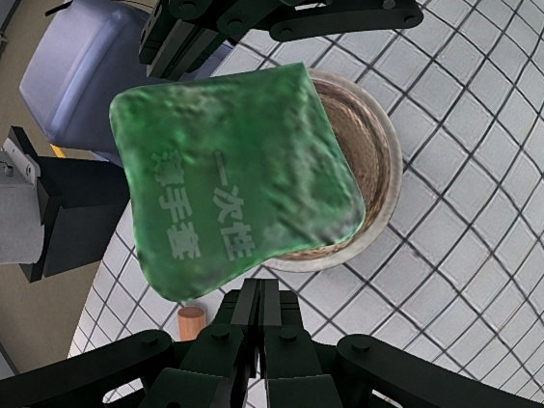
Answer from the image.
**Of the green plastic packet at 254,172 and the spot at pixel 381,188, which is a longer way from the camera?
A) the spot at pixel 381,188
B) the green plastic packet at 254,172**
A

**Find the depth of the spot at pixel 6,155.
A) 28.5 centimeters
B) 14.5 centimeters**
A

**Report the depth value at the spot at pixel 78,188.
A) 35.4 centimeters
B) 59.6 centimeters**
A

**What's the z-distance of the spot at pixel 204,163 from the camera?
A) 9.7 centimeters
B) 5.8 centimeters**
A

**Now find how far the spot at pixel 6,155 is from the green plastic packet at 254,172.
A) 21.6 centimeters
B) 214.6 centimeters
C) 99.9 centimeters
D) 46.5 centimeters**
D

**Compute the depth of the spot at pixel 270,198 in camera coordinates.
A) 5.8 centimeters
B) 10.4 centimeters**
B

